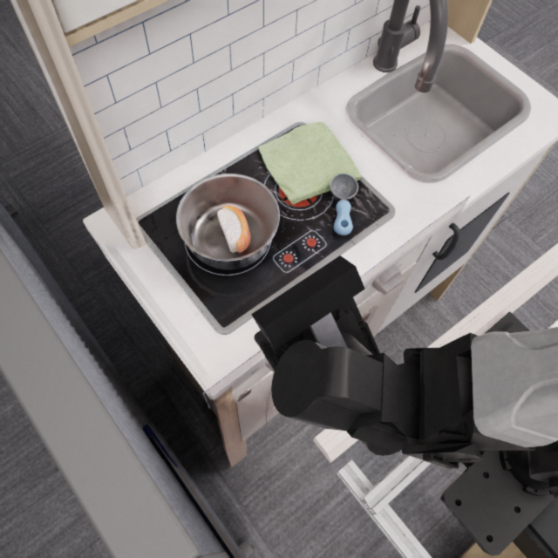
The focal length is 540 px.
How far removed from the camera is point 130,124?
1.971 feet

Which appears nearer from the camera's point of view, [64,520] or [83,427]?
[83,427]

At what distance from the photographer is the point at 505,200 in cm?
91.2

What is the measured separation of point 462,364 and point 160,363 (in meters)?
0.983

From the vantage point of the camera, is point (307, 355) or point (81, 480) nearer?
point (81, 480)

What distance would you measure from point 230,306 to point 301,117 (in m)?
0.307

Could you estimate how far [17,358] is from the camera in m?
0.376

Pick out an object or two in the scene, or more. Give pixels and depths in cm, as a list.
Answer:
- grey spoon (350, 186): 69.6 cm
- green cloth (305, 153): 71.9 cm

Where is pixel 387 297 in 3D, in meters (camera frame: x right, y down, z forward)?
(0.172, 0.030, 0.851)

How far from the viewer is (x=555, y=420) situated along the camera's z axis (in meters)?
0.309

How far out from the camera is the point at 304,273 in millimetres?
645

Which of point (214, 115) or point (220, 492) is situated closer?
point (214, 115)

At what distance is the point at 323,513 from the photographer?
44.17 inches

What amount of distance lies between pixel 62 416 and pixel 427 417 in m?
0.248

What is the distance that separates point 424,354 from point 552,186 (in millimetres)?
1349

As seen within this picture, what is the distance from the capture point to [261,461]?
3.815 feet

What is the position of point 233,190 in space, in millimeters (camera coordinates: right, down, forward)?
(-57, -110, 667)

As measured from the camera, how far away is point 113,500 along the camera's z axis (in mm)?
338
